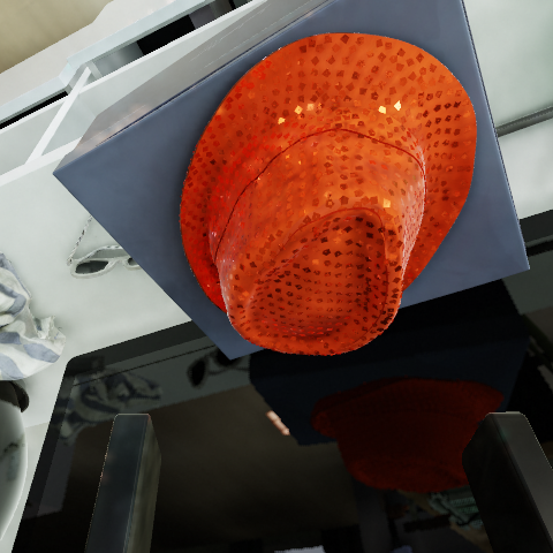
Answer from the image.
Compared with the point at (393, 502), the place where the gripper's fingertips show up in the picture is higher.
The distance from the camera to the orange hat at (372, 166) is 270 millimetres.
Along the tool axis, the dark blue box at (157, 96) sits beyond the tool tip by 293 millimetres.
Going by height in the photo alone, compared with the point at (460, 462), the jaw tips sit higher.
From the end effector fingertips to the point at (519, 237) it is 343 millimetres.
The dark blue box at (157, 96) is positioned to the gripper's left.
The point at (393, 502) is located 332 millimetres from the end effector's fingertips.
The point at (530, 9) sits 440 millimetres from the gripper's fingertips.
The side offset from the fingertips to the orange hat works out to 58 millimetres to the right.
